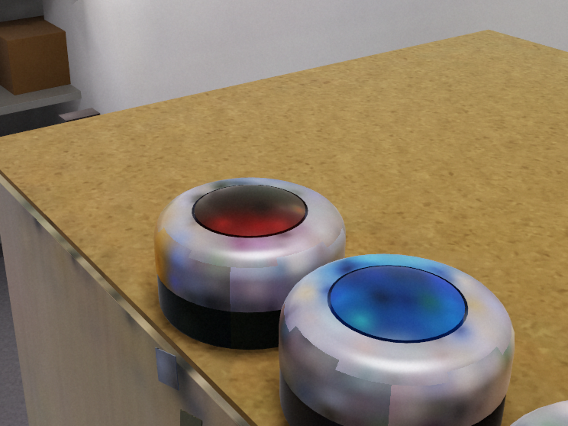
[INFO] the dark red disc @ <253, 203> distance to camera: 12.2 in.
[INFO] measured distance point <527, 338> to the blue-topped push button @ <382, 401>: 3.8 in.
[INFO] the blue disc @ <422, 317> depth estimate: 9.7 in.
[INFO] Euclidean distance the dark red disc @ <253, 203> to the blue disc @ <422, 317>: 3.5 in.
